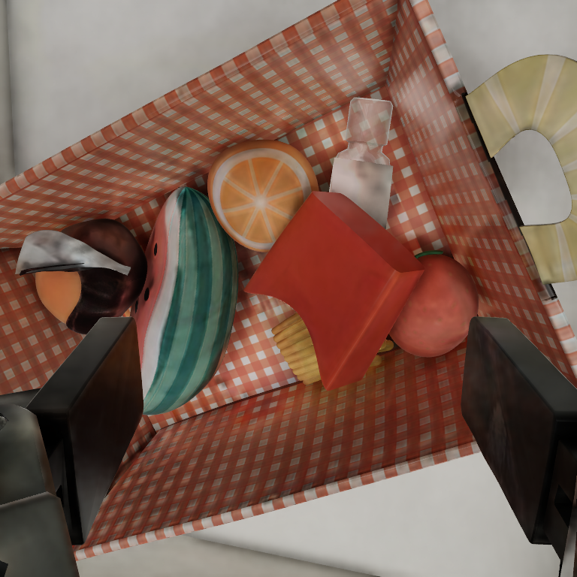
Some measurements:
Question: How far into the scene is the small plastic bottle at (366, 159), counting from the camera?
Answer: 290 millimeters.

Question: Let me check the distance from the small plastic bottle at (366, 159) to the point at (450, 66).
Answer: 85 millimeters.

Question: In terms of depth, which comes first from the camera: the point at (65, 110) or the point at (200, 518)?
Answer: The point at (200, 518).

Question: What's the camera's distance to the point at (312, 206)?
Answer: 275 millimeters.

